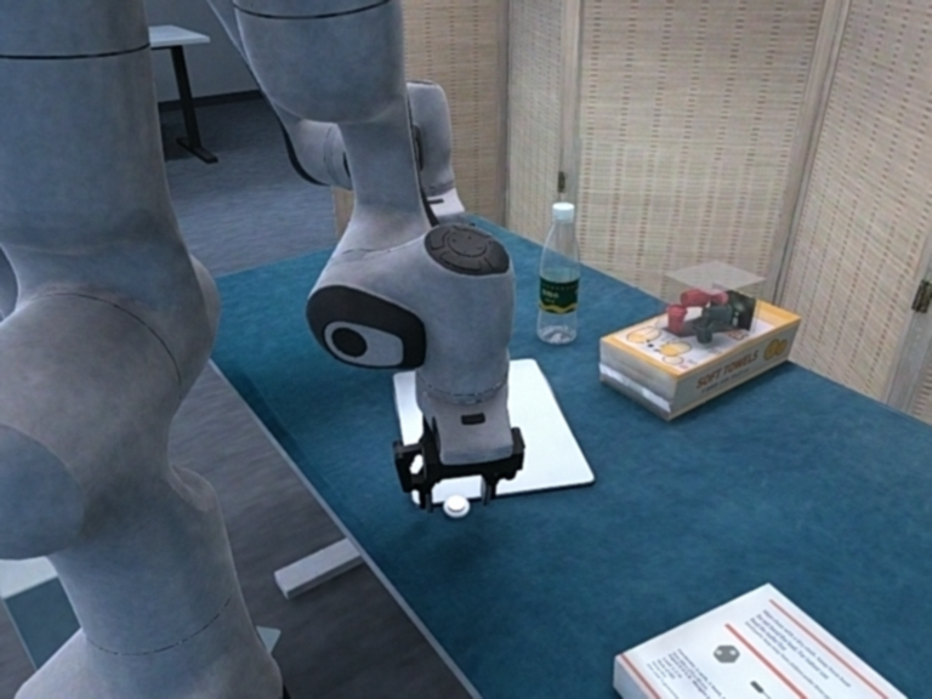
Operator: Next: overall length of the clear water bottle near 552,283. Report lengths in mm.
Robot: 195 millimetres.
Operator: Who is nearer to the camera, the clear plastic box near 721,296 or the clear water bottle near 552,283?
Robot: The clear plastic box.
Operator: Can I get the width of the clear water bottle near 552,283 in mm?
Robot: 58 millimetres.
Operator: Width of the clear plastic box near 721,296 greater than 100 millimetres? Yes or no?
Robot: Yes.
